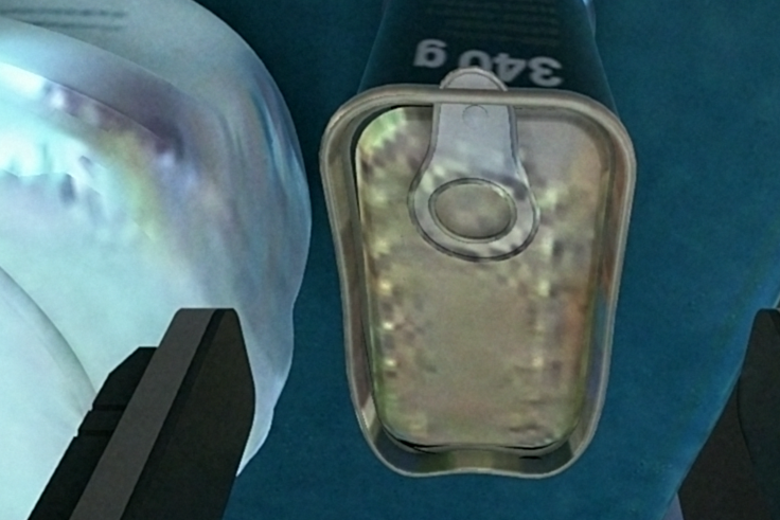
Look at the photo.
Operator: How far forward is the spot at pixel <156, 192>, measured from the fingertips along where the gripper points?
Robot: 0.036 metres
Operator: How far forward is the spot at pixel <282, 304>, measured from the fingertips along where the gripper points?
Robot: 0.052 metres
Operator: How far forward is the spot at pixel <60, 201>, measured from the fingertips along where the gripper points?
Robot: 0.026 metres
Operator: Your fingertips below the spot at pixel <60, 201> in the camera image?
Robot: yes
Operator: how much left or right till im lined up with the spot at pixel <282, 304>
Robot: left 0.048 metres
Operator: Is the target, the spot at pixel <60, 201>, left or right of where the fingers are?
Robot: left
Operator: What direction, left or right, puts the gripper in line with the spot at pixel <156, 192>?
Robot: left
